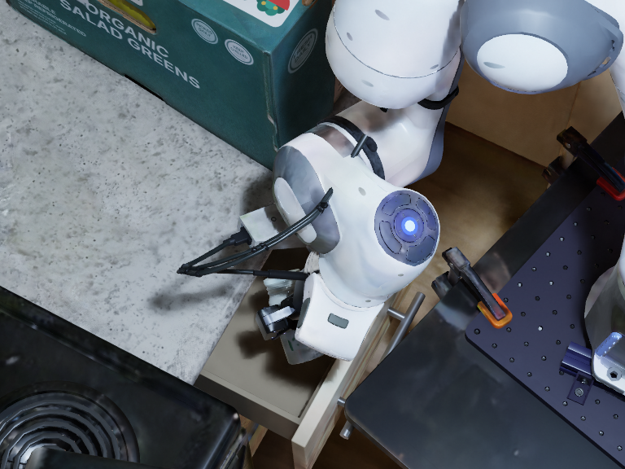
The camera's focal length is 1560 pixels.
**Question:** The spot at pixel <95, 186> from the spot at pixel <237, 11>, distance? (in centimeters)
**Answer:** roughly 35 cm

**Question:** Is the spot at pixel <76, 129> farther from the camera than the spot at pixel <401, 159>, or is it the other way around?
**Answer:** the spot at pixel <76, 129>

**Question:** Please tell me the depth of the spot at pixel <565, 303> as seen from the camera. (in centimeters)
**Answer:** roughly 176 cm

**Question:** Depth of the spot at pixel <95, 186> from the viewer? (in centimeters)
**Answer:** roughly 183 cm

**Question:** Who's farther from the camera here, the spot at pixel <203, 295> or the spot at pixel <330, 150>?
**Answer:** the spot at pixel <203, 295>

